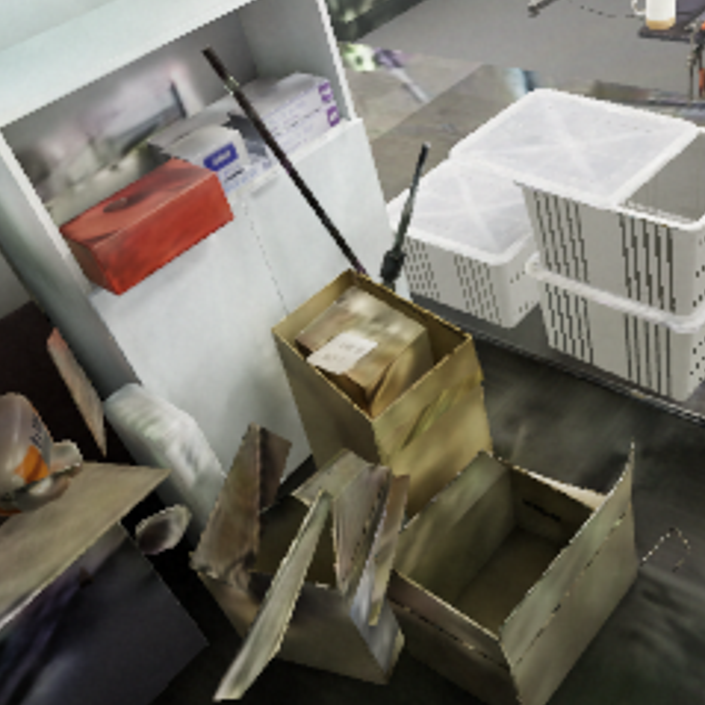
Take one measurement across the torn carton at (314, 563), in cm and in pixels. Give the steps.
Real span: about 39.0 cm
Edge pixels: (189, 558), (391, 567)
Span in the image = sqrt((391 - 189)^2 + (567 - 558)^2) = 202 px
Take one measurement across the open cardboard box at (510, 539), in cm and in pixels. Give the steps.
Real span: about 48.6 cm
Edge pixels: (442, 490), (610, 611)
Span in the image = sqrt((610 - 442)^2 + (611 - 490)^2) = 207 px
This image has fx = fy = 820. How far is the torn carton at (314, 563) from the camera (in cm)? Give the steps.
Distance = focal length * real span / span in the image = 820 * 39.0 / 202 = 158.3 cm
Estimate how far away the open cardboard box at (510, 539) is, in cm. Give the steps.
Distance = focal length * real span / span in the image = 820 * 48.6 / 207 = 192.5 cm
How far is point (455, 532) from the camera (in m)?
1.89
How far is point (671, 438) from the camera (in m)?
2.26
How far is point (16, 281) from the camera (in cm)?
200.7
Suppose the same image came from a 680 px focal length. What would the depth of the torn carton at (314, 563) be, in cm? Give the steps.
Distance = focal length * real span / span in the image = 680 * 39.0 / 202 = 131.3 cm
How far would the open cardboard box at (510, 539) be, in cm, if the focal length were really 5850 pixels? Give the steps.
Distance = focal length * real span / span in the image = 5850 * 48.6 / 207 = 1373.5 cm
